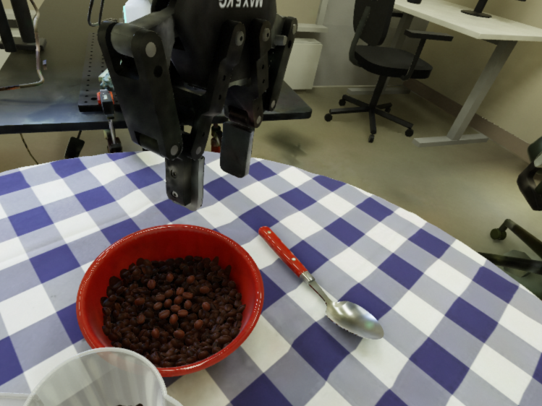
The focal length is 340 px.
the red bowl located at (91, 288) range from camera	285 mm
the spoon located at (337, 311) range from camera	371 mm
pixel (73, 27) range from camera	923 mm
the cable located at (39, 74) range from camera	583 mm
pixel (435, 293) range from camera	418 mm
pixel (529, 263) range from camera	1412 mm
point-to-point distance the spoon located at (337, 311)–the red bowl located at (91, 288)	250 mm
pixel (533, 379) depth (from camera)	352 mm
